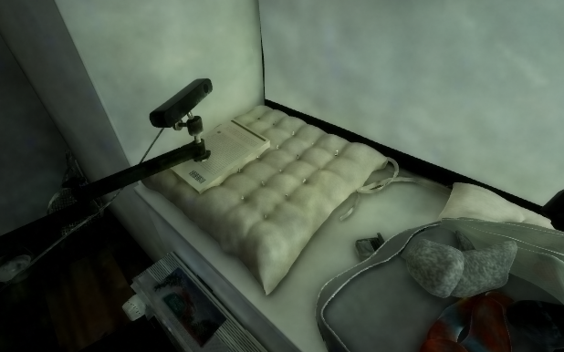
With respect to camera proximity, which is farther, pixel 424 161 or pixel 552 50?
pixel 424 161

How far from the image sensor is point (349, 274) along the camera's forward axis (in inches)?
18.94

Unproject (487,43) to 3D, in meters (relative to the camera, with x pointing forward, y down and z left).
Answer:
(0.472, -0.216, -0.332)

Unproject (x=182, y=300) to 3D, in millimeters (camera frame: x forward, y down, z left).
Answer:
(696, 303, 245)

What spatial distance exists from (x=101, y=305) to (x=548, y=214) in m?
1.333

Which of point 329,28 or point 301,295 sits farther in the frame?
point 329,28

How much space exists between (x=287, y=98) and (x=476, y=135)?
0.473 m

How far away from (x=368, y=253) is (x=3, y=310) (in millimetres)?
1593

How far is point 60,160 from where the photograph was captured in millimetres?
1457

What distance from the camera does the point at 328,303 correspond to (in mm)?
458

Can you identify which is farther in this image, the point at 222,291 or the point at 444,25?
the point at 222,291

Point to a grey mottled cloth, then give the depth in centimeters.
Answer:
(452, 269), 38.0 centimeters

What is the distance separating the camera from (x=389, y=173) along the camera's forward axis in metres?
0.727

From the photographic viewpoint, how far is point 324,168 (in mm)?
663

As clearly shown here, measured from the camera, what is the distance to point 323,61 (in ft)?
2.258

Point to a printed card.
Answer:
(198, 322)

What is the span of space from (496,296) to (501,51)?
0.372 meters

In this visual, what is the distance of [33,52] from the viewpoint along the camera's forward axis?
777 mm

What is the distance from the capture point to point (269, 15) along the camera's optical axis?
0.715 m
